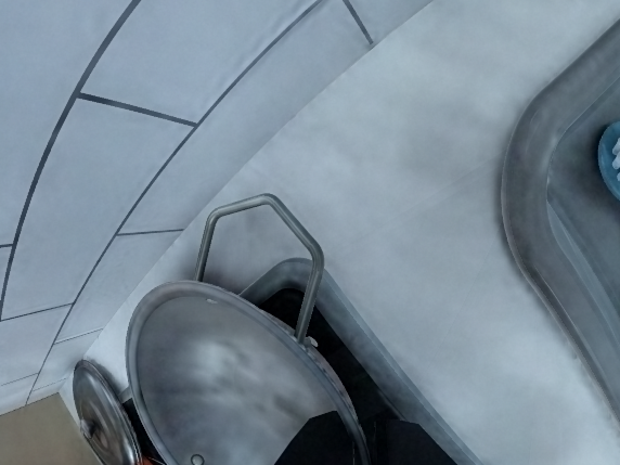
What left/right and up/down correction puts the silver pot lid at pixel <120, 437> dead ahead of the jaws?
left by 5 inches; down by 3 inches
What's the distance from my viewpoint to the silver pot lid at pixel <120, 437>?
5 inches
